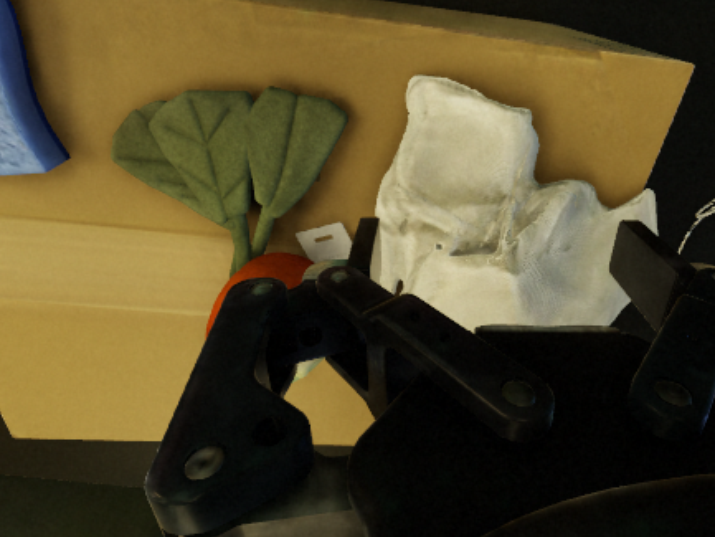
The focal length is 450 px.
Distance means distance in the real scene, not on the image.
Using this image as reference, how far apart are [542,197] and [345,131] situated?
126 millimetres

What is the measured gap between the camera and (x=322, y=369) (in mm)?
376

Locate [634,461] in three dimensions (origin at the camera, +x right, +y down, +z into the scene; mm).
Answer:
(44, 31, 68)

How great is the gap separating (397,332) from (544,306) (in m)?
0.205

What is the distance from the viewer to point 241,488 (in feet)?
0.235

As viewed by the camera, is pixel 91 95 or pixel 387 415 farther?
pixel 91 95

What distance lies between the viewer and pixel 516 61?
0.778 feet

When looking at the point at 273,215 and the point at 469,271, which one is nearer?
the point at 469,271

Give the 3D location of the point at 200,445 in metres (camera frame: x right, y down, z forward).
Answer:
(-0.023, 0.027, 0.076)

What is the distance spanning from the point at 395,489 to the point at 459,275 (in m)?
0.204

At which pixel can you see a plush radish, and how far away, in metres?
(182, 147), 0.268 metres

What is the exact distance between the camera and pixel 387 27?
0.234m

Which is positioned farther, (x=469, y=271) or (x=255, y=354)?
(x=469, y=271)

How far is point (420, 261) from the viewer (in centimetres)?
28.0

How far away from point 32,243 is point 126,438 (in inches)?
7.69

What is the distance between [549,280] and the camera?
26.3cm

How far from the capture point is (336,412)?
405 mm

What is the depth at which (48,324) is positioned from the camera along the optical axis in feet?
1.189
